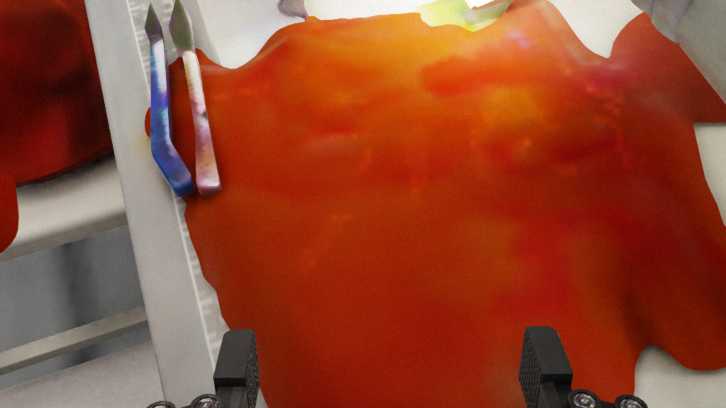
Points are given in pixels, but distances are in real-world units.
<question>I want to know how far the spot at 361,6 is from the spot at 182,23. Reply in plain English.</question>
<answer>They're about 3.8 inches apart.</answer>
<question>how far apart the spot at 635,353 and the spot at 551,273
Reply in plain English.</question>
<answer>Estimated: 1.9 inches.</answer>
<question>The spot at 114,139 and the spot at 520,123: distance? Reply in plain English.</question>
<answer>7.7 inches or so.</answer>
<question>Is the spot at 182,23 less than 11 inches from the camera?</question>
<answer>No</answer>
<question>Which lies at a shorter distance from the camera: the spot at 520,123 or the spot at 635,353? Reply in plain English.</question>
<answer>Going with the spot at 635,353.</answer>
